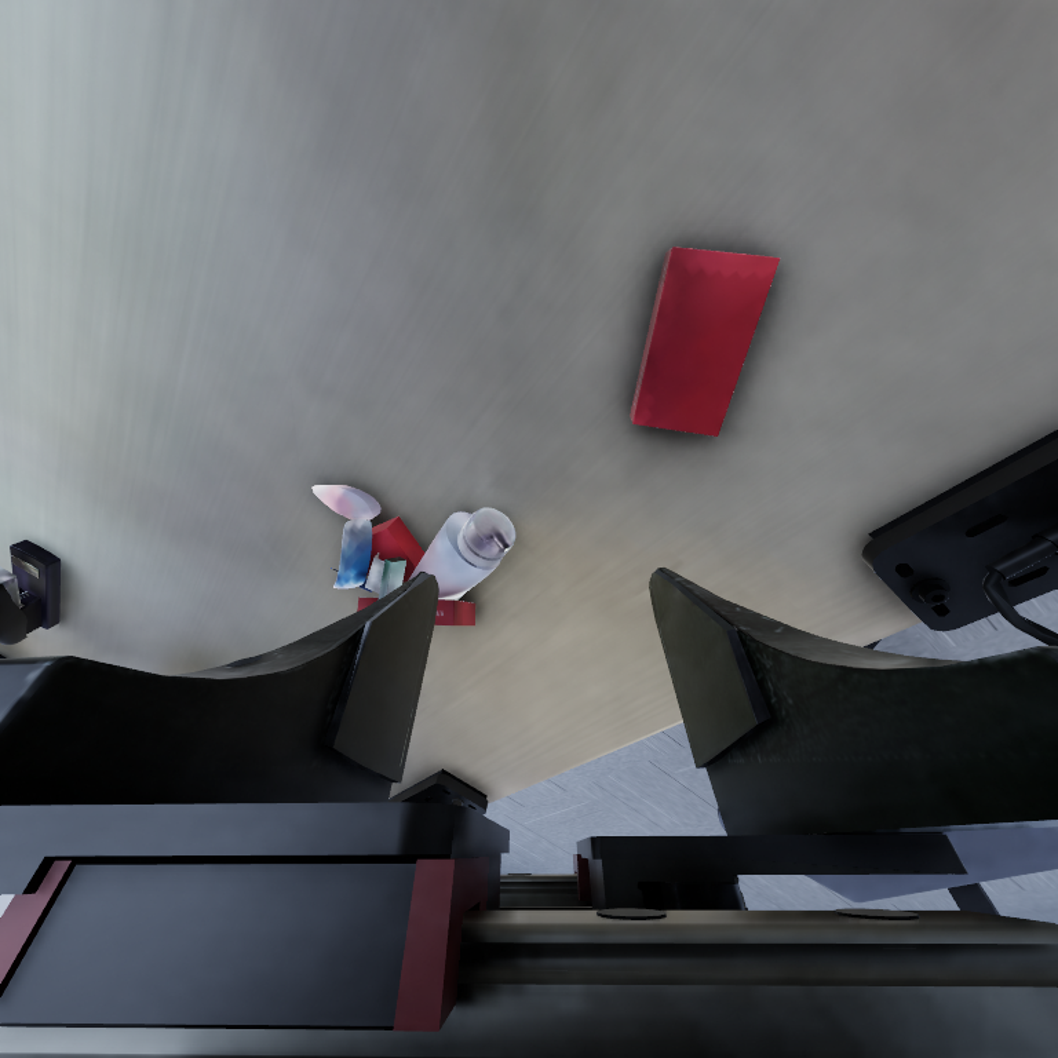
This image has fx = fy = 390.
Can you estimate how wide the red staple box seen at (x=712, y=324) actually is? Report lengths in metres.
Approx. 0.041 m
